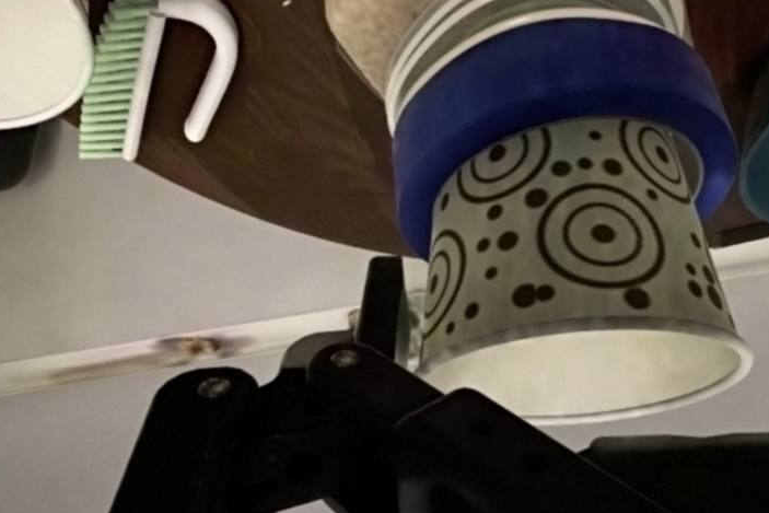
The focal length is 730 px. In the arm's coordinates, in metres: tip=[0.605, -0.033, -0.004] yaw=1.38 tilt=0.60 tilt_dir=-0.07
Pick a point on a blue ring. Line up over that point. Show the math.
Blue ring: pixel (605, 67)
Going straight down, the gripper lands at: (536, 7)
Offset right in the image ~ 0.007 m
Offset up in the image ~ 0.020 m, after correcting for the viewing angle (in raw pixels, the point is below the landing spot)
Image right, in the arm's axes = (cos(yaw), sin(yaw)) = (cos(1.38), sin(1.38)) = (0.190, 0.982)
Image up, in the arm's axes = (-sin(yaw), cos(yaw)) = (-0.982, 0.190)
Move = offset right * image right + offset up * image up = 0.007 * (0.190, 0.982) + 0.020 * (-0.982, 0.190) = (-0.018, 0.011) m
Goal = tip + move = (0.605, -0.033) + (-0.018, 0.011) = (0.587, -0.022) m
Distance to move = sqrt((-0.018)**2 + 0.011**2) = 0.021 m
Already lined up (within 0.02 m)? 0.021 >= 0.02, so no
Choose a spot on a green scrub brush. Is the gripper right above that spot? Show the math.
Green scrub brush: pixel (130, 76)
Going straight down, the gripper lands at: (536, 7)
Offset right in the image ~ -0.164 m
Offset up in the image ~ -0.115 m
Image right, in the arm's axes = (cos(yaw), sin(yaw)) = (cos(1.38), sin(1.38)) = (0.190, 0.982)
Image up, in the arm's axes = (-sin(yaw), cos(yaw)) = (-0.982, 0.190)
Move = offset right * image right + offset up * image up = -0.164 * (0.190, 0.982) + (-0.115) * (-0.982, 0.190) = (0.082, -0.183) m
Goal = tip + move = (0.605, -0.033) + (0.082, -0.183) = (0.687, -0.216) m
Distance to move = sqrt(0.082**2 + (-0.183)**2) = 0.201 m
Lined up (within 0.02 m)? 0.201 >= 0.02, so no
